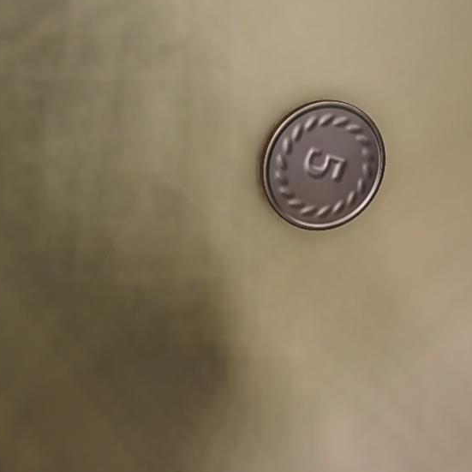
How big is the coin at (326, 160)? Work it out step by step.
Actual size ≈ 2.4 cm
Endpoints: (275, 212), (369, 117)
Size in the image = √((369 - 275)² + (212 - 117)²) = 134 px
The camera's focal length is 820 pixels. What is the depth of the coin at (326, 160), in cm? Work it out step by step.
Depth = focal length · actual size / size in the image = 820 · 2.4 / 134 = 14.7 cm
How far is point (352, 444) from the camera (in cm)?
16.8
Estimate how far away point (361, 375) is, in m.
0.16
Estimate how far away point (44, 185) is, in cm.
14.0
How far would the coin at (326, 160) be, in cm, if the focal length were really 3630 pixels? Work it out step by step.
Depth = focal length · actual size / size in the image = 3630 · 2.4 / 134 = 65.0 cm
